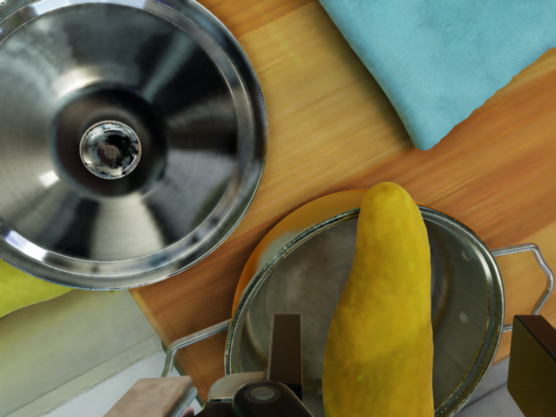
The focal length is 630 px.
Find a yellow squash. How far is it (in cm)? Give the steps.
Pixel: (385, 301)
Edges: (338, 300), (430, 299)
Span in the image = sqrt((430 - 338)**2 + (300 - 299)**2) = 92 px
True span ~ 2.8 cm
Depth = focal length * true span / span in the image = 630 * 2.8 / 92 = 19.2 cm
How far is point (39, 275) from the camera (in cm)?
19.9
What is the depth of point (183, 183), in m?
0.202
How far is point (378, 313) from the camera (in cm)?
18.3
